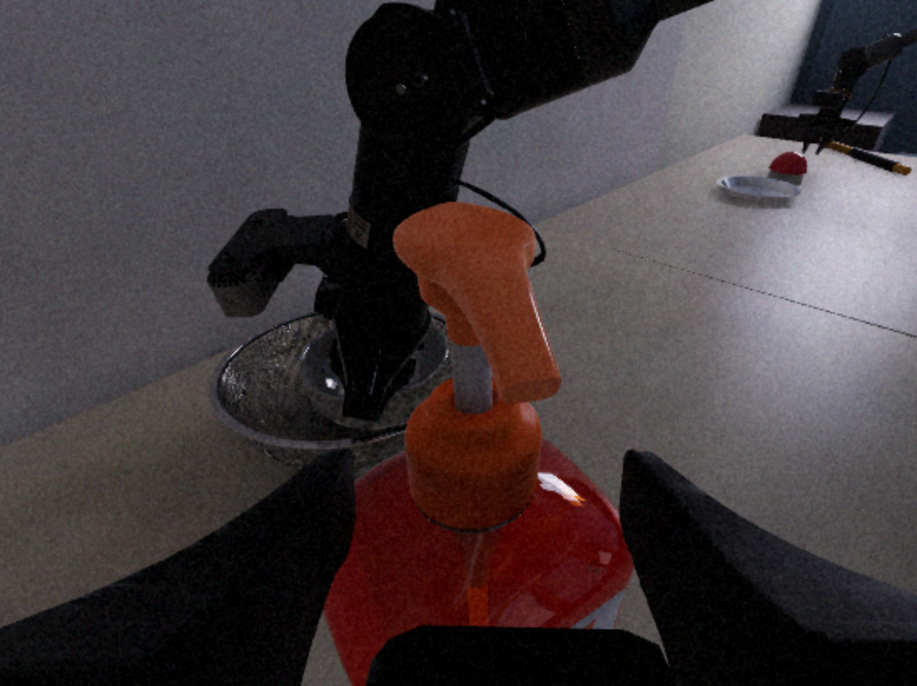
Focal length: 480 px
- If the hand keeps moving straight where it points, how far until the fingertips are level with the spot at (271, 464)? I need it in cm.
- Close to 26.1 cm.
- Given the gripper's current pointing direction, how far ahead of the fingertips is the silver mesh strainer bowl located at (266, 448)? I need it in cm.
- About 20.5 cm, forward only.
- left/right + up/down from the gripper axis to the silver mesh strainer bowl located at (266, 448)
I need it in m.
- In gripper coordinates, pointing the fingers straight at the silver mesh strainer bowl located at (266, 448) calls for a shift of 0.168 m to the left and 0.111 m down.
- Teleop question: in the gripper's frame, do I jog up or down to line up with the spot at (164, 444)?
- In the gripper frame, the vertical direction toward the spot at (164, 444) is down.
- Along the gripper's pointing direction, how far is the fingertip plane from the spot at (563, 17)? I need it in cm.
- Roughly 11.4 cm.
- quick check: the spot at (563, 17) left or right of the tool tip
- Going by the photo, right.
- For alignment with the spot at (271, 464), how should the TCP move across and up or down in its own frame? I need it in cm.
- The sideways and vertical offset from the gripper's axis to the spot at (271, 464) is 19.7 cm to the left and 16.1 cm down.
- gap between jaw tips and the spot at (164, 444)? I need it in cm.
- About 44.2 cm straight-line.
